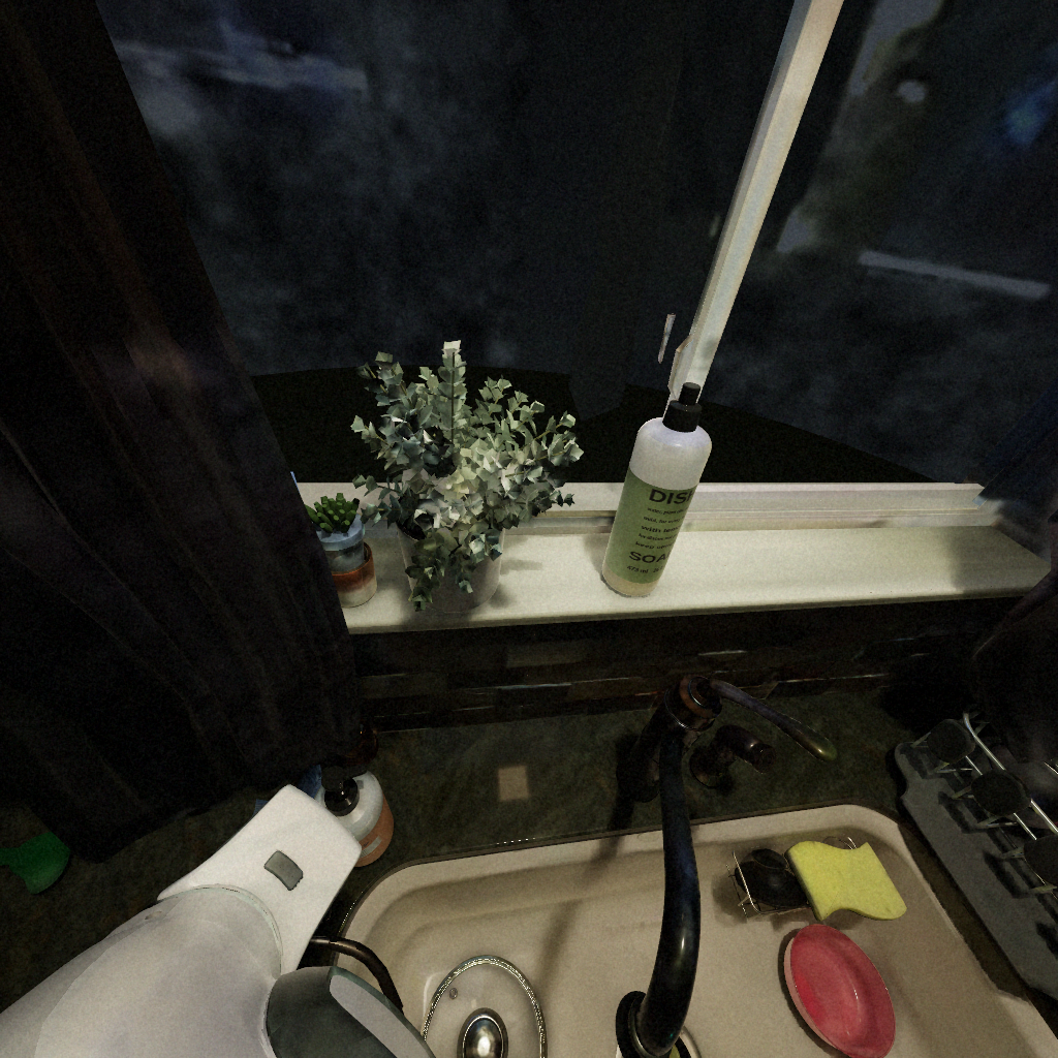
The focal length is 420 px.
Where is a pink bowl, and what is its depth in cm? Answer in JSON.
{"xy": [842, 1016], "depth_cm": 55.5}
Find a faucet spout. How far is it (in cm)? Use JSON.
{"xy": [679, 946], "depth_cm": 24.3}
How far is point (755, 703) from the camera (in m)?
0.356
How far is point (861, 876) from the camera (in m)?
0.537
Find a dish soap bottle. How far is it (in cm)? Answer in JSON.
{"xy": [650, 474], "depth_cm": 34.8}
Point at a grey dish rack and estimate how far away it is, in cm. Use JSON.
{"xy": [961, 820], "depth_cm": 53.5}
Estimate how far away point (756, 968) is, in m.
0.589
